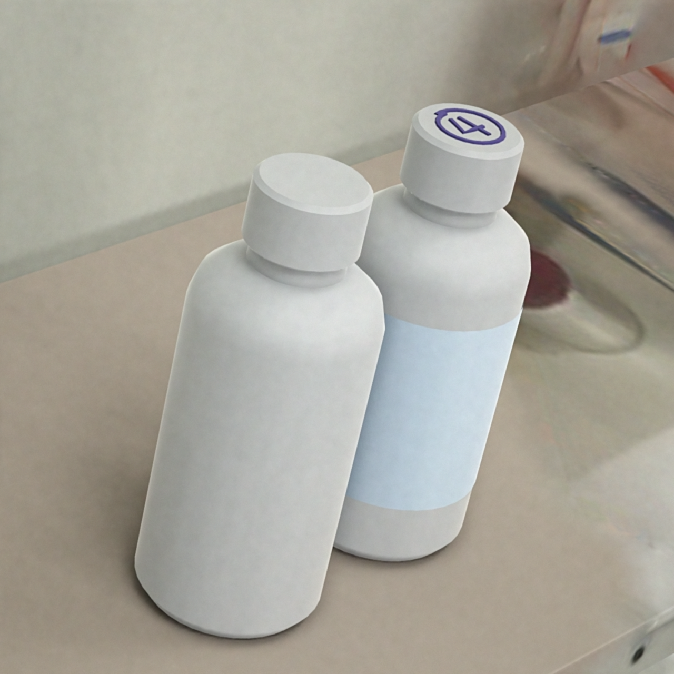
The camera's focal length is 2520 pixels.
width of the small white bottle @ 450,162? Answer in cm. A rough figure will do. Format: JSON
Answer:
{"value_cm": 3}
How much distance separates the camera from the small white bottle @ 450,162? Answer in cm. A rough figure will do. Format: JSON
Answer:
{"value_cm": 58}
